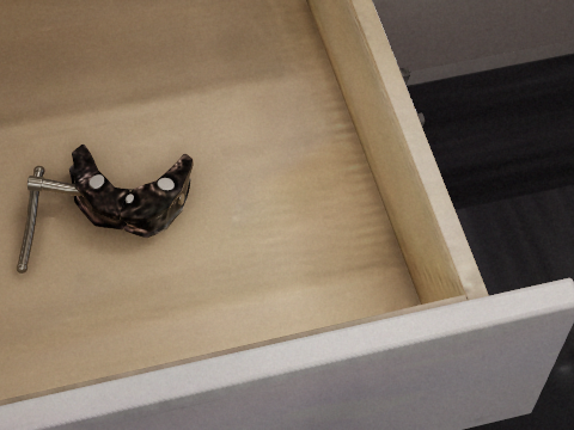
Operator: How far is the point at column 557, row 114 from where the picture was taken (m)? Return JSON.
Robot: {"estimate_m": 2.119}
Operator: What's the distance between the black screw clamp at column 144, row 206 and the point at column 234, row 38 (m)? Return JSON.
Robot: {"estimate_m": 0.154}
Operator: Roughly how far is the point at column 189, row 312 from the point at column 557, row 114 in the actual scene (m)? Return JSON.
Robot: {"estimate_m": 1.074}
